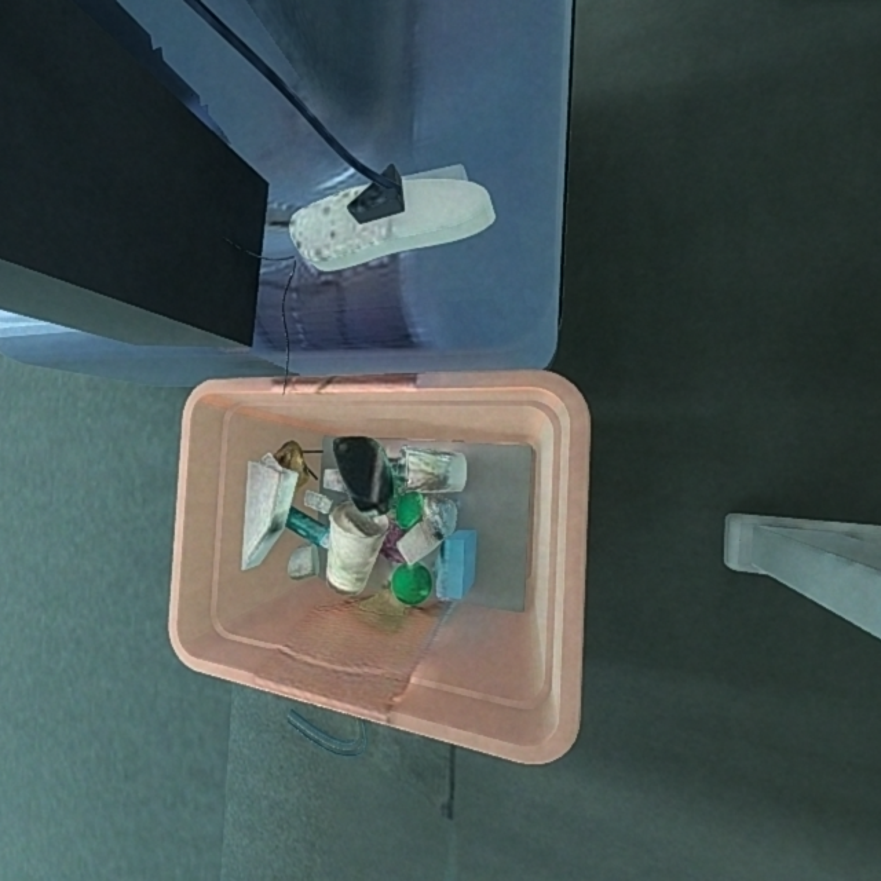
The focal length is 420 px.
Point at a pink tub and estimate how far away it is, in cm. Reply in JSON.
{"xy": [472, 604], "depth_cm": 55.2}
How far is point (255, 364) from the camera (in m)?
0.478
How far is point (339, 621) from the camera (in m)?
0.507
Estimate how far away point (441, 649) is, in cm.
44.6
